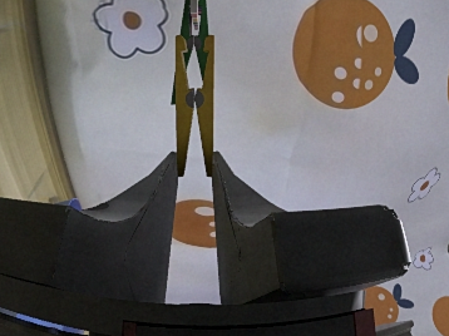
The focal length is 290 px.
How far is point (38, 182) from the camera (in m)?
0.34
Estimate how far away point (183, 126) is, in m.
0.14
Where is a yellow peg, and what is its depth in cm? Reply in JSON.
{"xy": [203, 112], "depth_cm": 13.8}
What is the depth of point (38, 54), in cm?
33.7
